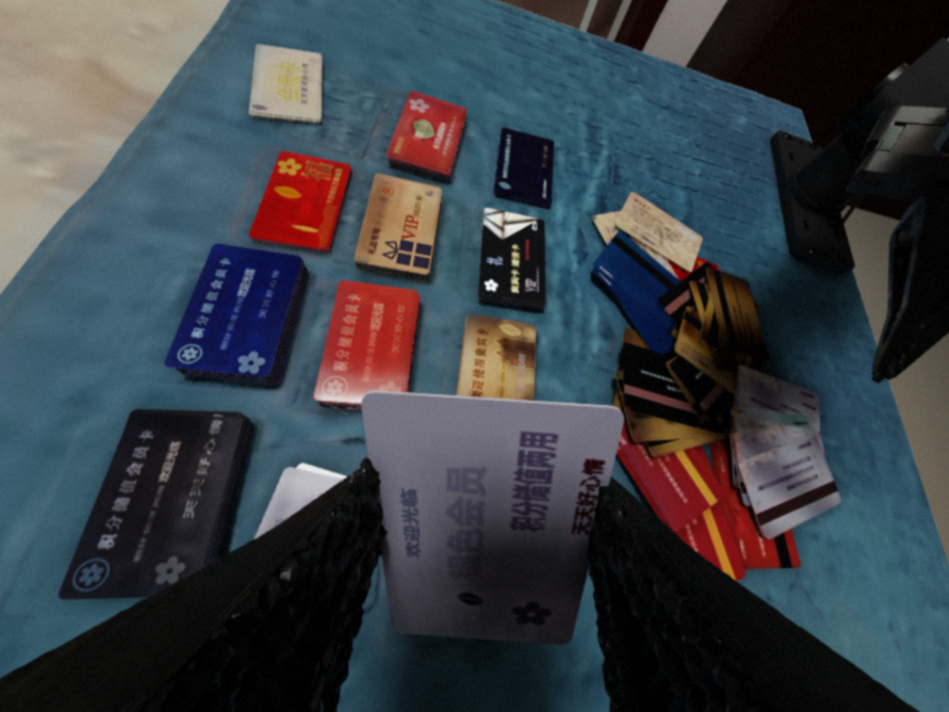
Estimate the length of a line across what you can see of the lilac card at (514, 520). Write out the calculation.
Actual size ~ 5.1 cm
Edge pixels: (383, 512), (593, 525)
Apparent size = sqrt((593 - 383)**2 + (525 - 512)**2) = 210 px
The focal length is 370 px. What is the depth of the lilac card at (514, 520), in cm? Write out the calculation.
Distance = focal length * actual size / apparent size = 370 * 5.1 / 210 = 9.0 cm
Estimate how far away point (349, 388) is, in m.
0.233
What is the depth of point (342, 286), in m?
0.258
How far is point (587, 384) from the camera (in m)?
0.289
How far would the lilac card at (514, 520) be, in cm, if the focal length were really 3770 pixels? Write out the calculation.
Distance = focal length * actual size / apparent size = 3770 * 5.1 / 210 = 91.6 cm
